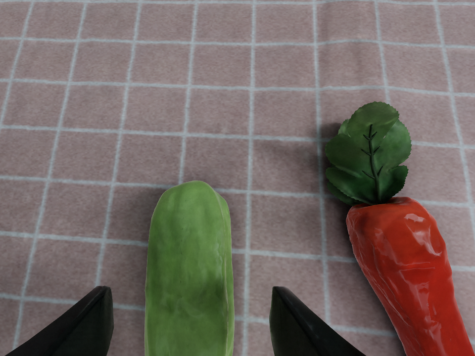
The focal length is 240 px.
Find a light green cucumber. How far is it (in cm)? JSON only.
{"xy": [197, 290], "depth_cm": 11.0}
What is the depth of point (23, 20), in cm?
20.5
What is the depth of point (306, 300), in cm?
14.7
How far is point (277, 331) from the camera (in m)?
0.090
